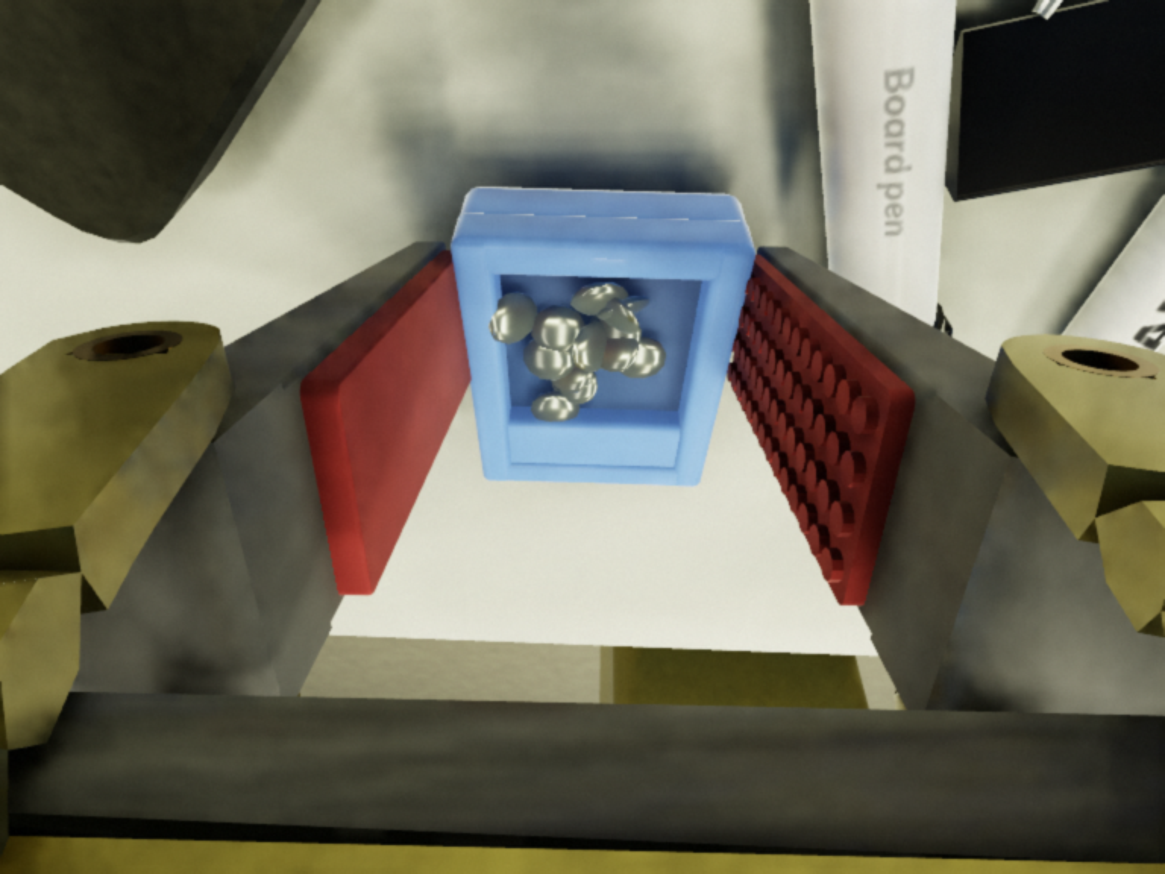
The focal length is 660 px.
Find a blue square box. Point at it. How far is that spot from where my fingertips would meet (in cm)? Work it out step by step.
Where the fingertips would meet: pixel (599, 320), depth ≈ 10.6 cm
Blue square box: pixel (616, 392), depth ≈ 11.1 cm
Ahead = object depth - fingertip depth = 11.1 - 10.6 = 0.5 cm
Right of the fingertips ≈ 0.3 cm
Down from the fingertips ≈ 1.1 cm
Total distance = √(ahead² + right² + down²) = √(0.5² + 0.3² + 1.1²) = 1.2 cm
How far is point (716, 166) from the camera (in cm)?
10.5
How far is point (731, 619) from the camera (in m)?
0.218
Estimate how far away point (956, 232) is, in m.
0.112
